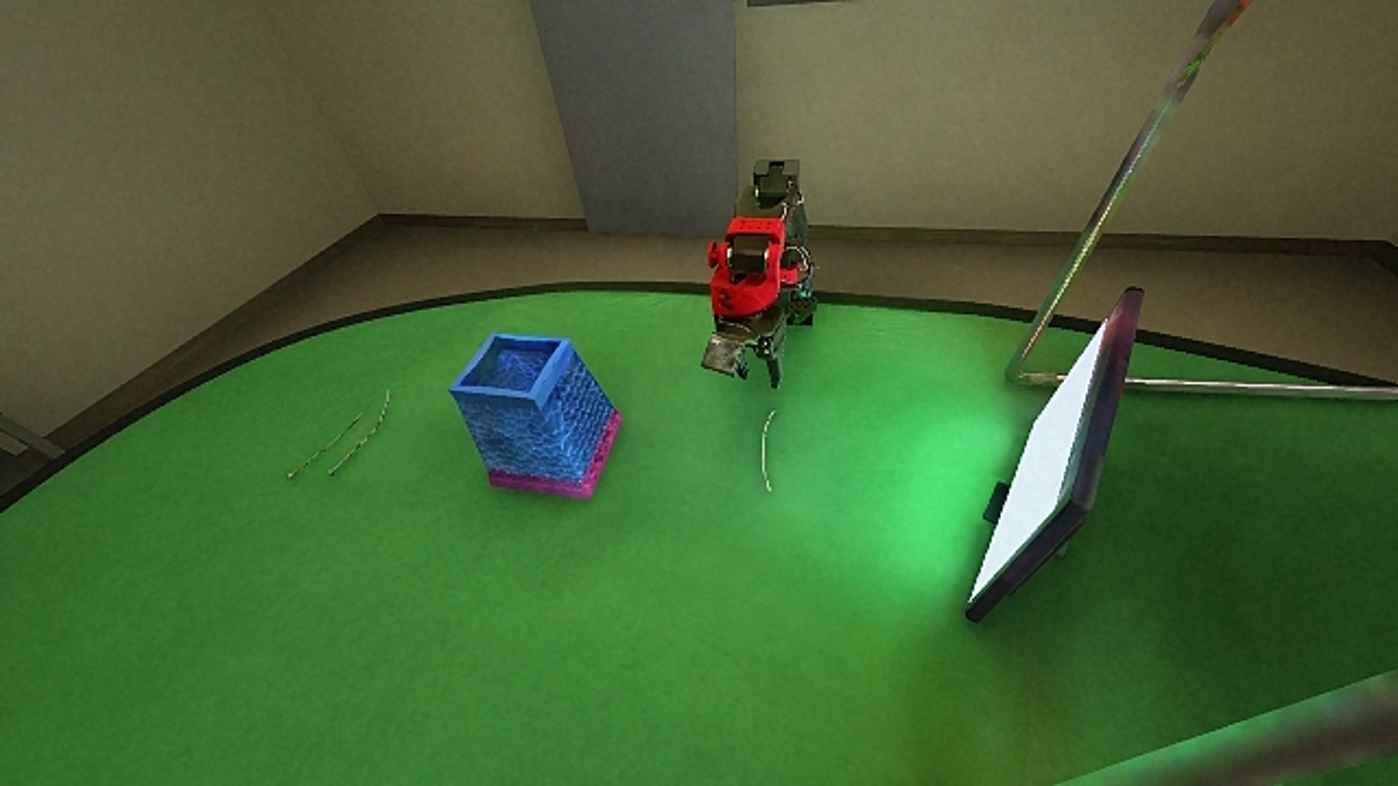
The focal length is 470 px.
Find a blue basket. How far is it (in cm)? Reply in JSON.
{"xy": [529, 411], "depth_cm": 45.6}
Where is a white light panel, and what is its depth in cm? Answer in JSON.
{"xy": [1056, 516], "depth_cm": 28.9}
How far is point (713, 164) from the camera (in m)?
2.23
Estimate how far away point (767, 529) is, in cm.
49.4
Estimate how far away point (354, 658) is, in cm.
43.6
